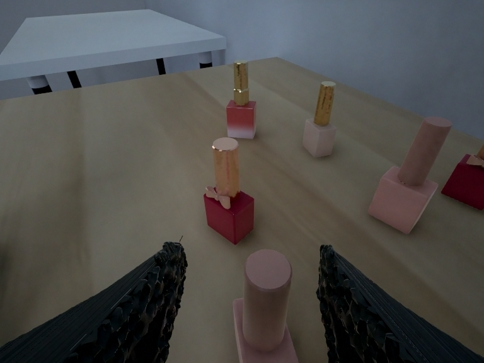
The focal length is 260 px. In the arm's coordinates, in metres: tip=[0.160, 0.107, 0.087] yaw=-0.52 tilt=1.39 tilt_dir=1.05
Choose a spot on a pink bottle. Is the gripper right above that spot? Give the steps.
Pink bottle: at (406, 206)
Going straight down, the gripper lands at: (249, 306)
Offset right in the picture ≈ 0.109 m
Offset up in the picture ≈ 0.084 m
Picture right, in the arm's axes = (cos(yaw), sin(yaw)) = (cos(-0.52), sin(-0.52)) = (0.868, -0.497)
Picture up, in the arm's axes = (-sin(yaw), cos(yaw)) = (0.497, 0.868)
Move = offset right × picture right + offset up × picture up = 0.109 × (0.868, -0.497) + 0.084 × (0.497, 0.868) = (0.136, 0.019) m
Goal = tip + move = (0.160, 0.107) + (0.136, 0.019) = (0.296, 0.126) m
Length of the move = √(0.136² + 0.019²) = 0.137 m
Lined up (within 0.02 m)? 0.137 ≥ 0.02, so no
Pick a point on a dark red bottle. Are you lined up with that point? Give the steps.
Dark red bottle: at (229, 224)
Going straight down, the gripper lands at: (249, 306)
Offset right in the picture ≈ -0.016 m
Offset up in the picture ≈ 0.064 m
Picture right, in the arm's axes = (cos(yaw), sin(yaw)) = (cos(-0.52), sin(-0.52)) = (0.868, -0.497)
Picture up, in the arm's axes = (-sin(yaw), cos(yaw)) = (0.497, 0.868)
Move = offset right × picture right + offset up × picture up = -0.016 × (0.868, -0.497) + 0.064 × (0.497, 0.868) = (0.018, 0.064) m
Goal = tip + move = (0.160, 0.107) + (0.018, 0.064) = (0.178, 0.171) m
Length of the move = √(0.018² + 0.064²) = 0.066 m
Lined up (within 0.02 m)? 0.066 ≥ 0.02, so no
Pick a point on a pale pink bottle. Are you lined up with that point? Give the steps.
Pale pink bottle: at (322, 143)
Going straight down, the gripper lands at: (249, 306)
Offset right in the picture ≈ 0.067 m
Offset up in the picture ≈ 0.183 m
Picture right, in the arm's axes = (cos(yaw), sin(yaw)) = (cos(-0.52), sin(-0.52)) = (0.868, -0.497)
Picture up, in the arm's axes = (-sin(yaw), cos(yaw)) = (0.497, 0.868)
Move = offset right × picture right + offset up × picture up = 0.067 × (0.868, -0.497) + 0.183 × (0.497, 0.868) = (0.149, 0.126) m
Goal = tip + move = (0.160, 0.107) + (0.149, 0.126) = (0.309, 0.233) m
Length of the move = √(0.149² + 0.126²) = 0.195 m
Lined up (within 0.02 m)? 0.195 ≥ 0.02, so no
